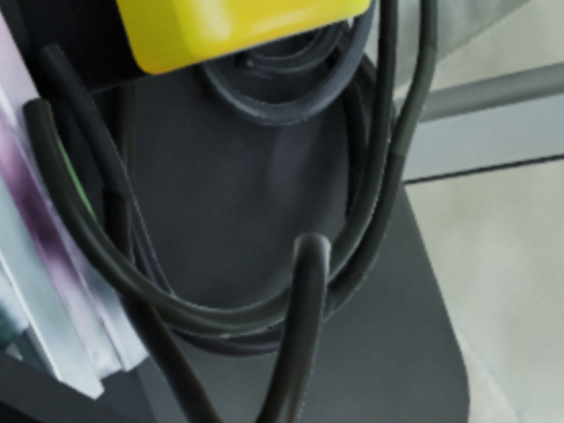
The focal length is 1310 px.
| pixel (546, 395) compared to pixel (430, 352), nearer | pixel (430, 352) |
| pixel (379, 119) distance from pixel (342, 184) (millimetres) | 36 |
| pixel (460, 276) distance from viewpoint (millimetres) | 2041 |
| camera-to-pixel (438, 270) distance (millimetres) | 1996 |
